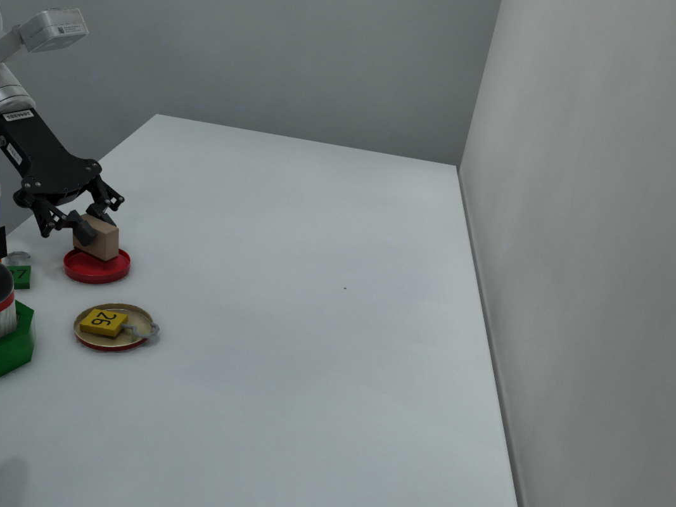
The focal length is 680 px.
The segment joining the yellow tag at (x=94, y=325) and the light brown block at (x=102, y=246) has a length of 9.8 cm.
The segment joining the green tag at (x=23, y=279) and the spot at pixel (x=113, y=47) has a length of 58.9 cm.
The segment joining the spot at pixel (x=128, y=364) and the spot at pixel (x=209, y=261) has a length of 19.0 cm.
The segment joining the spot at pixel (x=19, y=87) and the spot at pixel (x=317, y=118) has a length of 53.3 cm.
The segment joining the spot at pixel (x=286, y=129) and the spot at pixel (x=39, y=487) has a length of 78.5 cm.
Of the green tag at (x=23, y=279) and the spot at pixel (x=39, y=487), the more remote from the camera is the green tag at (x=23, y=279).
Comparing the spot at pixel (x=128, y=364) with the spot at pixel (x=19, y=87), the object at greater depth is the spot at pixel (x=19, y=87).
